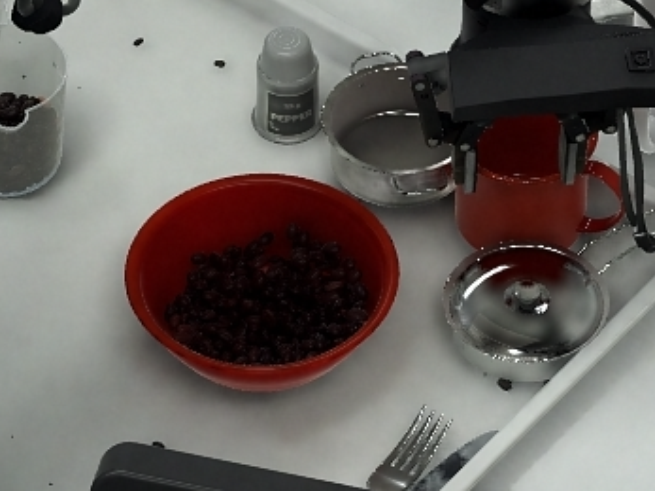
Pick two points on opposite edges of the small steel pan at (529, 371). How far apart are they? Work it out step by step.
Physical span ≈ 10.0 cm
Opposite edges: (447, 321), (609, 298)
Span in pixels = √((609 - 447)² + (321 - 298)²) = 164 px
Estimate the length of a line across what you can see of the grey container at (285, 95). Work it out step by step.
Physical span ≈ 3.9 cm
Opposite edges: (256, 85), (319, 85)
Span in pixels = 319 - 256 = 63 px
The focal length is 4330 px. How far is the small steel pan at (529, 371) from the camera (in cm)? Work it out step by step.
Distance = focal length × physical span / span in pixels = 4330 × 10.0 / 164 = 264.0 cm
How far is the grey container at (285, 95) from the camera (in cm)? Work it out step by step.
Distance = focal length × physical span / span in pixels = 4330 × 3.9 / 63 = 268.0 cm
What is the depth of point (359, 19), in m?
2.83
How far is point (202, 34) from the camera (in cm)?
280.8
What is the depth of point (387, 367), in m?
2.61
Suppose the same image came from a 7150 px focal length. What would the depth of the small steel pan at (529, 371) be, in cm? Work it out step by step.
Distance = focal length × physical span / span in pixels = 7150 × 10.0 / 164 = 436.0 cm
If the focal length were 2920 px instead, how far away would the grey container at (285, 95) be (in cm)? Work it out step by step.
Distance = focal length × physical span / span in pixels = 2920 × 3.9 / 63 = 180.8 cm
